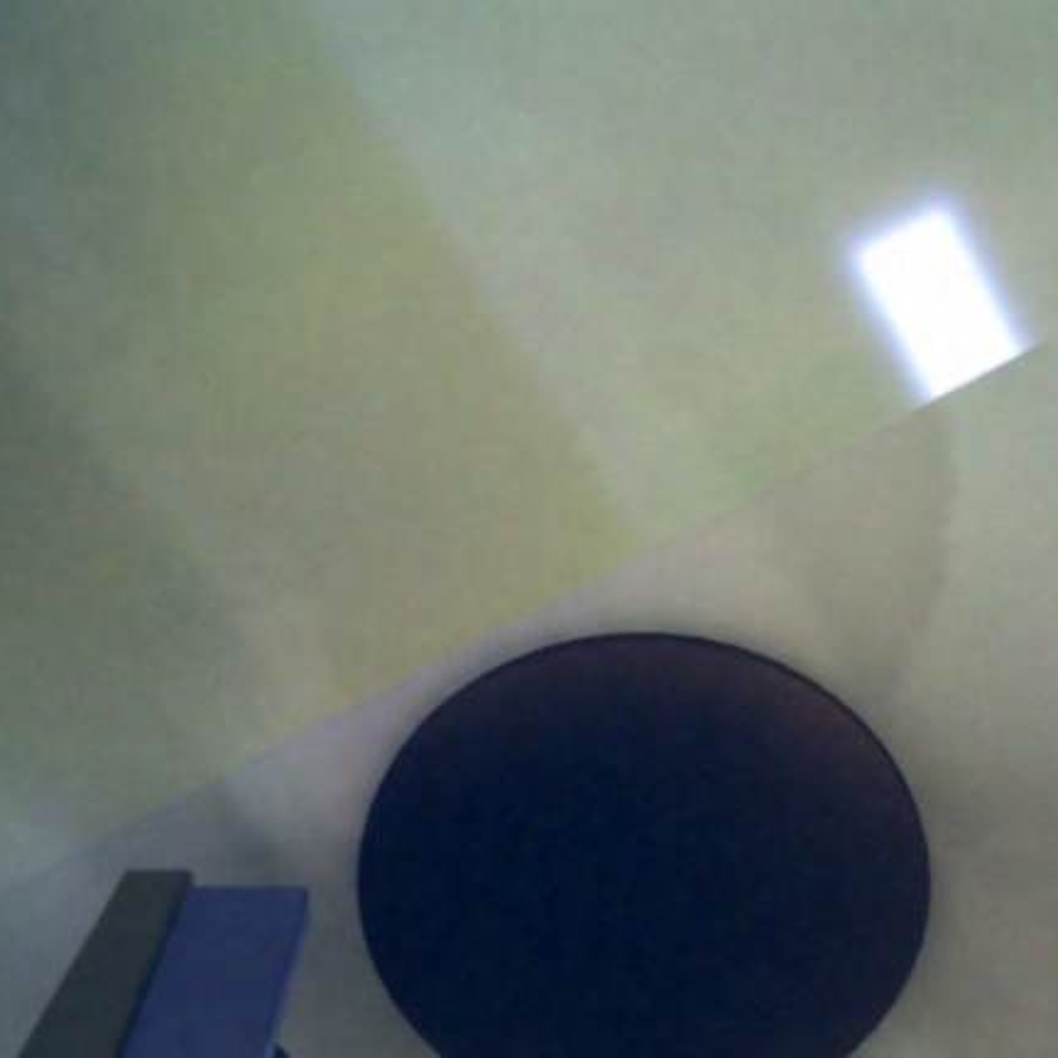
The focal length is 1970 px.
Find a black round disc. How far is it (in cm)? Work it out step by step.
Pixel: (611, 819)
Opposite edges: (360, 844), (925, 844)
Apparent span = 925 − 360 = 565 px
Real span ≈ 4.1 cm
Distance from the camera = focal length × real span ÷ apparent span = 1970 × 4.1 ÷ 565 = 14.3 cm
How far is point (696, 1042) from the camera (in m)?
0.15
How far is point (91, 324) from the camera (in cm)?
13.0
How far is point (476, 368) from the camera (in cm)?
13.1
